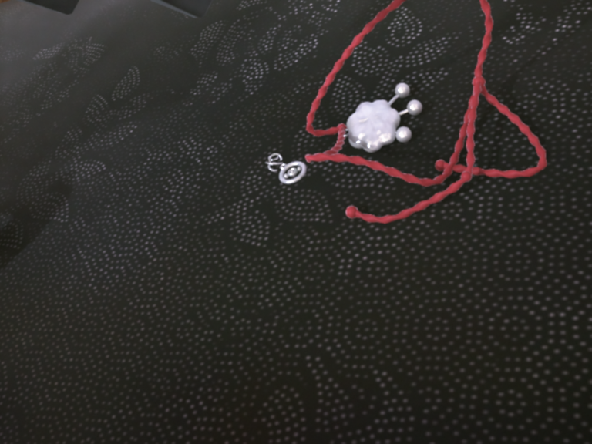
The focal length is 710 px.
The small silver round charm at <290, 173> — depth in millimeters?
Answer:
301 mm
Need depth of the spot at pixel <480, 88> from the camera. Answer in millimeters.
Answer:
271 mm
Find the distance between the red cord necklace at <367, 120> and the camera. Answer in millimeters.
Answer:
293 mm
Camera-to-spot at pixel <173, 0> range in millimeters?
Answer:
217 mm
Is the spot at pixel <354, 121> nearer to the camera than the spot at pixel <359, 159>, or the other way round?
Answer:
the spot at pixel <359, 159>
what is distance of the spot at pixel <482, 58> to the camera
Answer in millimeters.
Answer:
270 mm
